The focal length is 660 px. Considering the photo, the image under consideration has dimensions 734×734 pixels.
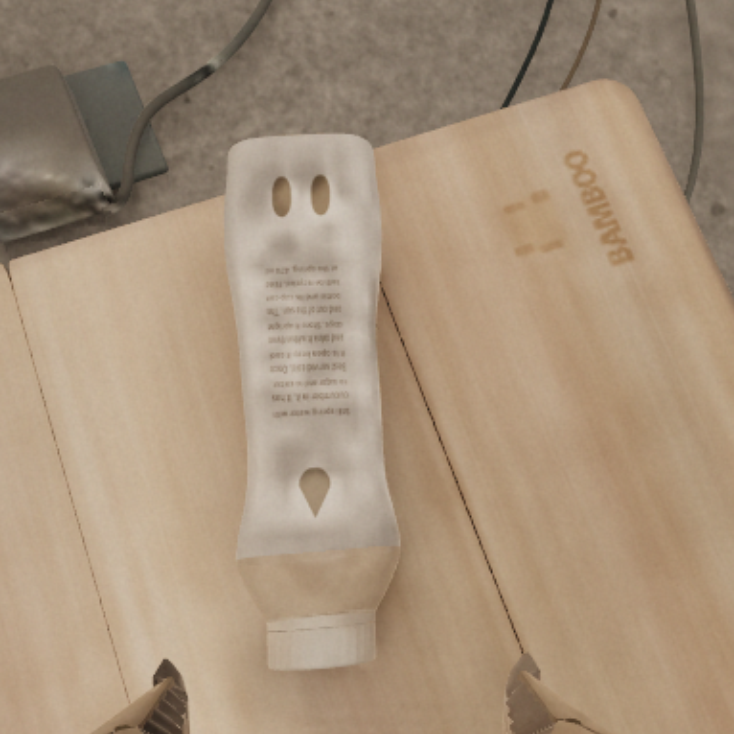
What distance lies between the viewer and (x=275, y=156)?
0.879ft

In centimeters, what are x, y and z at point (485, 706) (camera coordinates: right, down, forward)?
(4.8, 13.5, 24.5)

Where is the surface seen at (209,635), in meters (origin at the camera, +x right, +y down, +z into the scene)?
(-0.065, 0.109, 0.253)

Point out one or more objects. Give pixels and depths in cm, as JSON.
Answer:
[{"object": "white bottle", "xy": [296, 533], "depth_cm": 21.5}]

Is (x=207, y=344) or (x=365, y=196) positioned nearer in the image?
(x=365, y=196)

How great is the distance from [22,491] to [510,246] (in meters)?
0.24

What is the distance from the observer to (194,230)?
0.32 m

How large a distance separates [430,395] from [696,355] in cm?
11.8

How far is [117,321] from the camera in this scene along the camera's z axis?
0.30 meters

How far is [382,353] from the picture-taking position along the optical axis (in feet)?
0.99

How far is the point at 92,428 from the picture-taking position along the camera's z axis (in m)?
0.29

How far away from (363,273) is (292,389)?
0.05 m

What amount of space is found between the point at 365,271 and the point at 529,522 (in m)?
0.12

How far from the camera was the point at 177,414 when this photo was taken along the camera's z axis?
289 mm

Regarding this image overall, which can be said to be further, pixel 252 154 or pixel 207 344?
pixel 207 344

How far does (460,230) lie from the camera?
12.74 inches

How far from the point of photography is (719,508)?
0.28m
